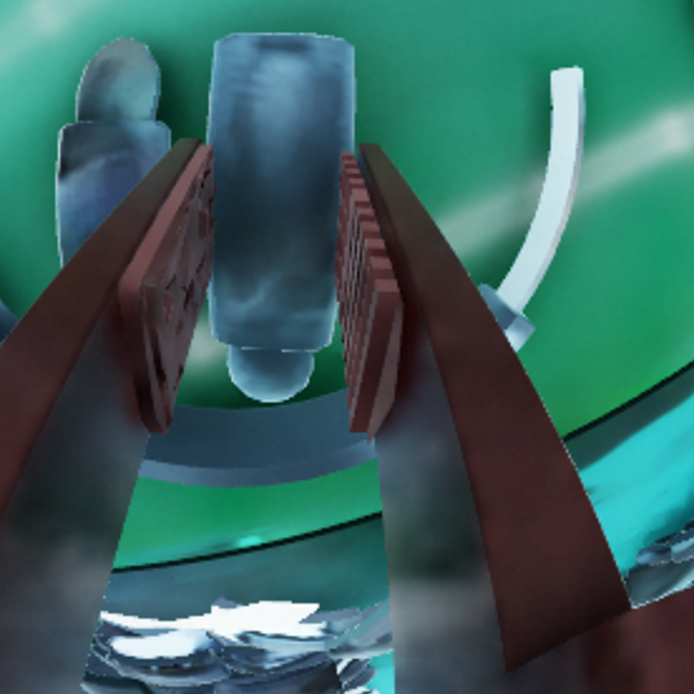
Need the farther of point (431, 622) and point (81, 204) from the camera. point (81, 204)
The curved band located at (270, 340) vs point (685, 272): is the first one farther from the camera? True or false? False
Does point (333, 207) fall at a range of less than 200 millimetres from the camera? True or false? True
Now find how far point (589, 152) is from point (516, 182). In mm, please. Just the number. 25
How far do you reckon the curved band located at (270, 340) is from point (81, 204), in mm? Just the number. 53
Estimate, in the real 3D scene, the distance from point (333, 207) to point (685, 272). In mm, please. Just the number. 135
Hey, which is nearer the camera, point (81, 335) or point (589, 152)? point (81, 335)
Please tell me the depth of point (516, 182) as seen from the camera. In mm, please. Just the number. 116
